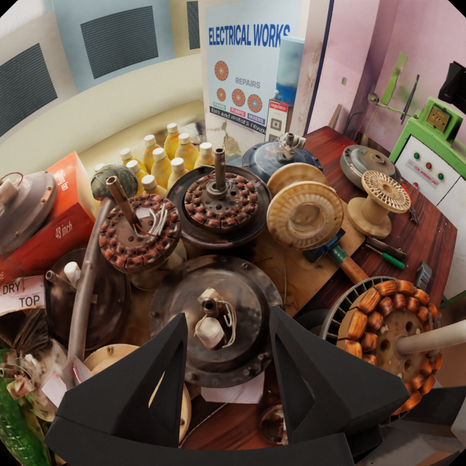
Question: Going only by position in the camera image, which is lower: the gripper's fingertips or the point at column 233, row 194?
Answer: The gripper's fingertips.

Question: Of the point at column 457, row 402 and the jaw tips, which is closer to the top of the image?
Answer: The jaw tips.

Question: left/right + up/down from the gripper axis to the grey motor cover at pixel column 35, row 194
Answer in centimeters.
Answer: 31.9 centimeters left and 4.7 centimeters up.

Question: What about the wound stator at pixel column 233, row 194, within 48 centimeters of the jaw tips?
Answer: Yes.

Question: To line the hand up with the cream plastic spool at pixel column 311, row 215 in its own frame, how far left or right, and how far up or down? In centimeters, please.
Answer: 14.2 centimeters right and 1.9 centimeters down.

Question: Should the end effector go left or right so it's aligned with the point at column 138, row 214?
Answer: Left.

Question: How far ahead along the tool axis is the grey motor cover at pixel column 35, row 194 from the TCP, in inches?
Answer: 7.4 inches.

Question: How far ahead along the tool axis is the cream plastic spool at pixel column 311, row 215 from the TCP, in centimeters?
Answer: 24.2 centimeters.

